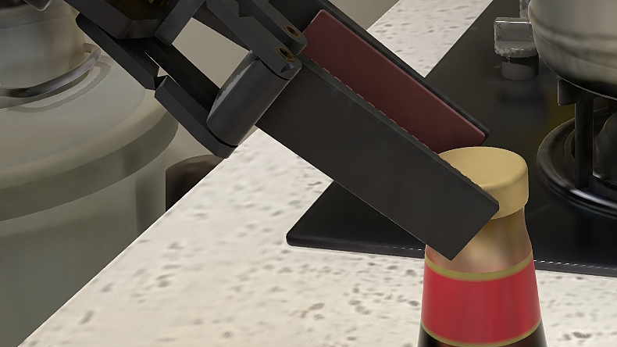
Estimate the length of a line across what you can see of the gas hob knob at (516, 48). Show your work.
True size ≈ 4.9 cm
Opposite edges: (516, 18), (516, 79)
Apparent size = 79 - 18 = 61 px
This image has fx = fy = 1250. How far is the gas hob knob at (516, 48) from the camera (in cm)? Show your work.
Depth = focal length * true size / apparent size = 1250 * 4.9 / 61 = 100.4 cm
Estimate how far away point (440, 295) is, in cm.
40.5
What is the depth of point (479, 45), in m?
1.095
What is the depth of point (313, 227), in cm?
78.7
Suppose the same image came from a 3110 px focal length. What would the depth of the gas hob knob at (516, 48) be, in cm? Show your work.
Depth = focal length * true size / apparent size = 3110 * 4.9 / 61 = 249.8 cm
